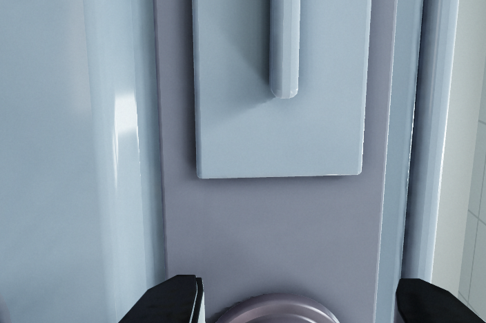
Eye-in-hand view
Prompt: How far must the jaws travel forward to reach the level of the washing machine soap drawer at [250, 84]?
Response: about 3.6 cm

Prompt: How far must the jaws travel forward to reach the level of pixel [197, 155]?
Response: about 3.5 cm

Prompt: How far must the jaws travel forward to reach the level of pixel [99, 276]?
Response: about 2.2 cm

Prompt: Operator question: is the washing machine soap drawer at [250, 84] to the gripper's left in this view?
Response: yes

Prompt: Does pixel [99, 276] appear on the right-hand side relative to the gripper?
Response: no

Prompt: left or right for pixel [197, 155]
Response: left

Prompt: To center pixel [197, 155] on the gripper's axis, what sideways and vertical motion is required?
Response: left: 2.7 cm; up: 2.8 cm

